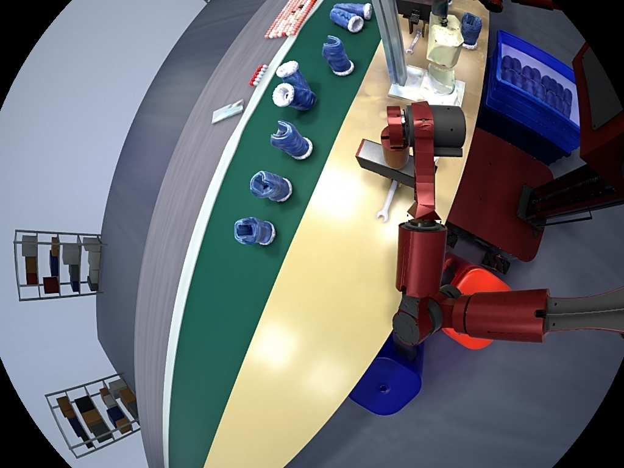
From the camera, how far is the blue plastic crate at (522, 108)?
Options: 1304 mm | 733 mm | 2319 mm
733 mm
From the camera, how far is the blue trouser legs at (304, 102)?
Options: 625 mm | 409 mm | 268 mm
625 mm
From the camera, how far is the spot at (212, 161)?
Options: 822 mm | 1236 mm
822 mm
